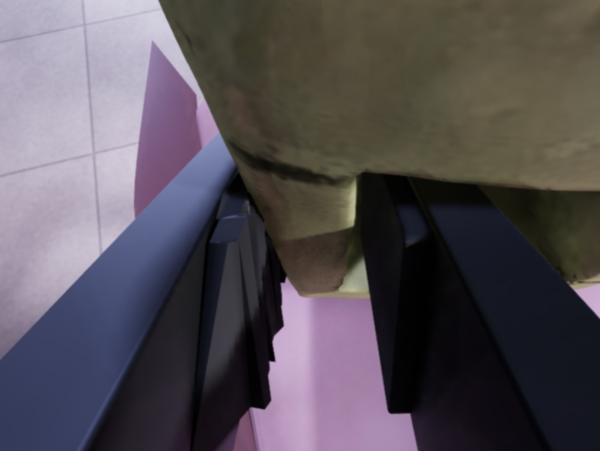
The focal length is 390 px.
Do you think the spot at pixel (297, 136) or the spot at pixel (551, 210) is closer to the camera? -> the spot at pixel (297, 136)
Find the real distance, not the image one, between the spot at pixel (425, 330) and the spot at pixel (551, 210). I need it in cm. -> roughly 6.6 cm
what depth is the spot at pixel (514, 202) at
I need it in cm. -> roughly 9.6 cm
